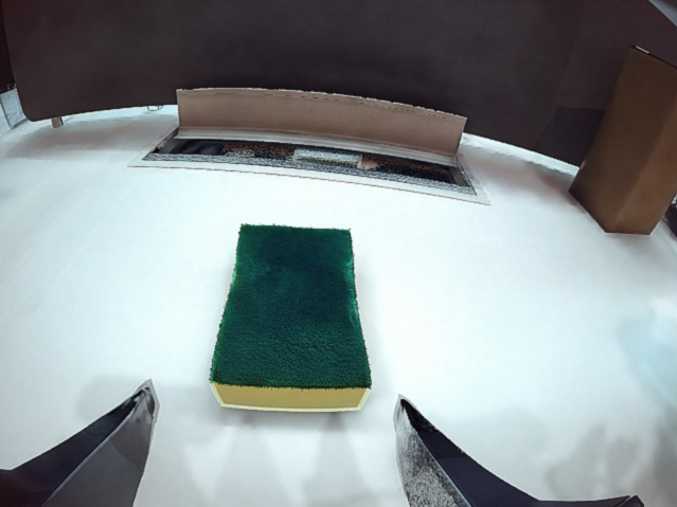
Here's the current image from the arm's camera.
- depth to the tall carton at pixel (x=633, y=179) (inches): 9.8
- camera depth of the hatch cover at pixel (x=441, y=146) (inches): 14.5
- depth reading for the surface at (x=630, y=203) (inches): 10.6
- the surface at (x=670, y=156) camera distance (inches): 8.6
